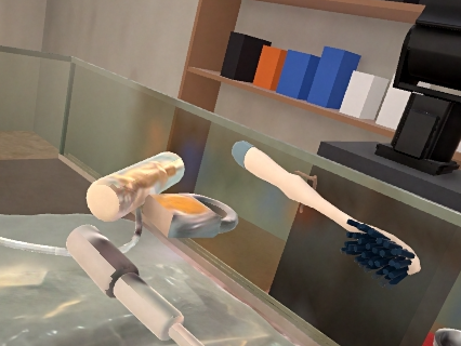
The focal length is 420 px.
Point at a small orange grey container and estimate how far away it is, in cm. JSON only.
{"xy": [195, 217], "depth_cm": 13.9}
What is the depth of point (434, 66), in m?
0.370
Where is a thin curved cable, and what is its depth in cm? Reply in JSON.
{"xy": [2, 241], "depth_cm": 11.2}
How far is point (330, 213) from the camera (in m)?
0.184
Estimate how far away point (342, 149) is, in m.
0.406
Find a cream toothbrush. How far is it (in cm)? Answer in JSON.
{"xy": [397, 268], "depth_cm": 14.5}
